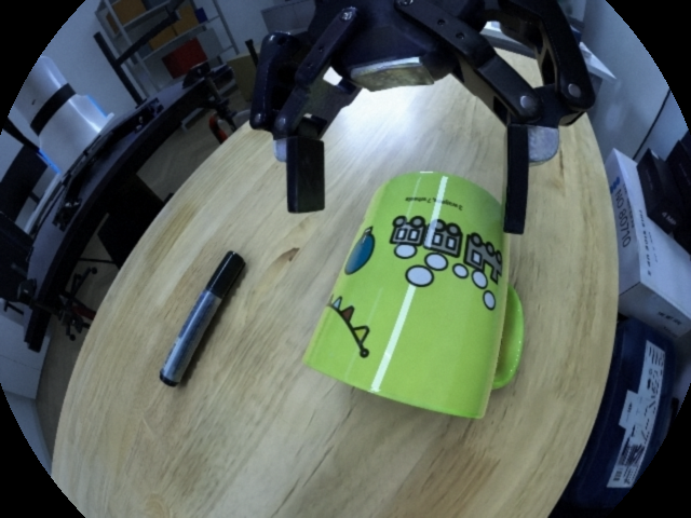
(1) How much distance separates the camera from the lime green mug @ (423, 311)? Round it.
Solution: About 0.08 m from the camera.
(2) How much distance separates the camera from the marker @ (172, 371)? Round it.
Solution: About 0.15 m from the camera.
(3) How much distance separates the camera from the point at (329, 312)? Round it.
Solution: About 0.10 m from the camera.
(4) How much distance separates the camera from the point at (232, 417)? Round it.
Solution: About 0.15 m from the camera.
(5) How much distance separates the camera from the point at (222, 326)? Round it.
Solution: About 0.18 m from the camera.
